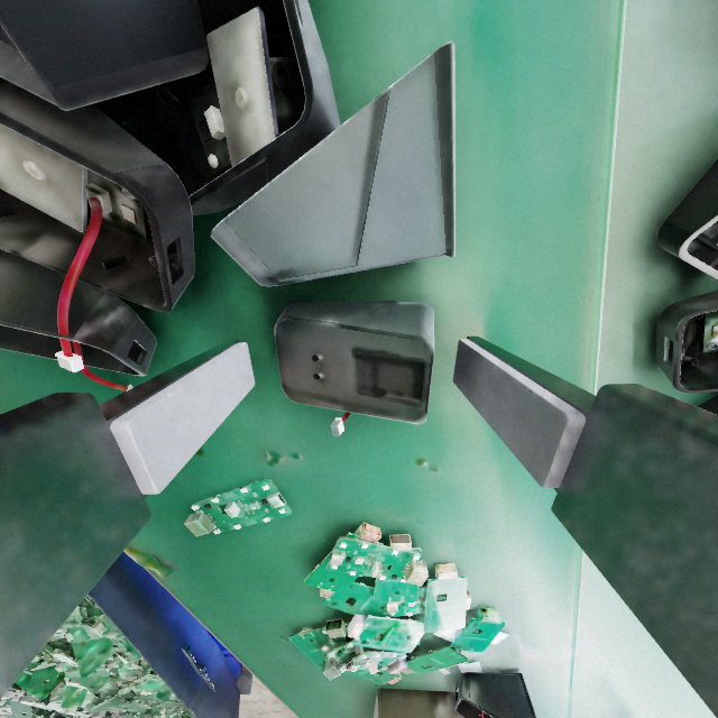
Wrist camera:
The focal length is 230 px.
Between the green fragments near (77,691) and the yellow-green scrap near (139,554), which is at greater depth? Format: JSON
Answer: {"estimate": "green fragments"}
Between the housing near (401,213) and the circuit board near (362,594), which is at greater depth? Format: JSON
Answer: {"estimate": "circuit board"}
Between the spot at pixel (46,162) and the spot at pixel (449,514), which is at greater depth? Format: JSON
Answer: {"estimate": "spot at pixel (449,514)"}
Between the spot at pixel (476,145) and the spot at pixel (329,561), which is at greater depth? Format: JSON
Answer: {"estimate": "spot at pixel (329,561)"}
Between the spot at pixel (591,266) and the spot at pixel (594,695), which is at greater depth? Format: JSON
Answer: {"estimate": "spot at pixel (594,695)"}
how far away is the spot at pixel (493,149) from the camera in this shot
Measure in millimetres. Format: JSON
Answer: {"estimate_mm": 82}
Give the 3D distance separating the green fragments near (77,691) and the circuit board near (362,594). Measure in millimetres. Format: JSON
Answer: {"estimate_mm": 587}
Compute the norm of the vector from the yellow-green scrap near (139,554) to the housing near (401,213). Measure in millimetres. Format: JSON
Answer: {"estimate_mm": 250}
